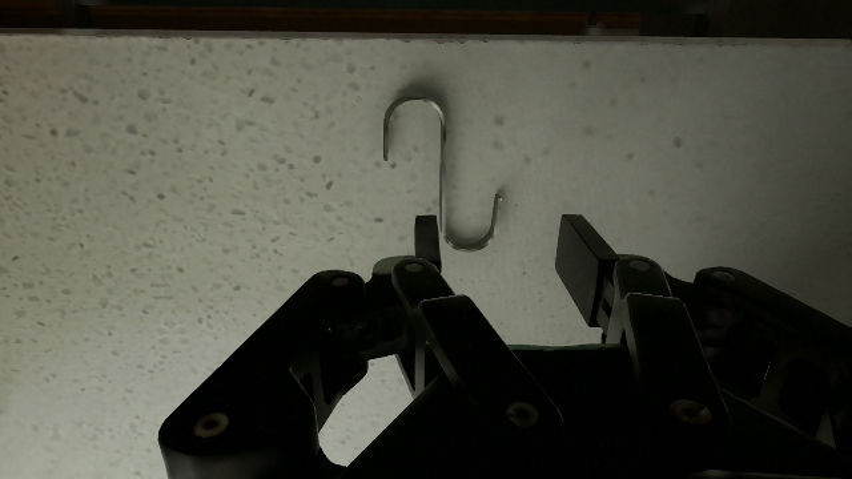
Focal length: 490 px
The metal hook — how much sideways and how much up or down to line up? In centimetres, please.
3.3cm to the left and 4.2cm up
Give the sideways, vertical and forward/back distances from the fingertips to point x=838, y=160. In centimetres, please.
15.1cm to the right, 1.6cm up and 4.2cm forward
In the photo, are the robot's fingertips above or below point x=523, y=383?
above
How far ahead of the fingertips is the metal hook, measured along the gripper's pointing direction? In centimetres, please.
3.5cm
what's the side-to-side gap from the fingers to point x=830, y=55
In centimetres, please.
13.2cm to the right
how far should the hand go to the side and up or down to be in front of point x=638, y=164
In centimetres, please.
6.5cm to the right and 1.5cm up
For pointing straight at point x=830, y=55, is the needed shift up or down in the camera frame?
up
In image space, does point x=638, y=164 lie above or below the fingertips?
above
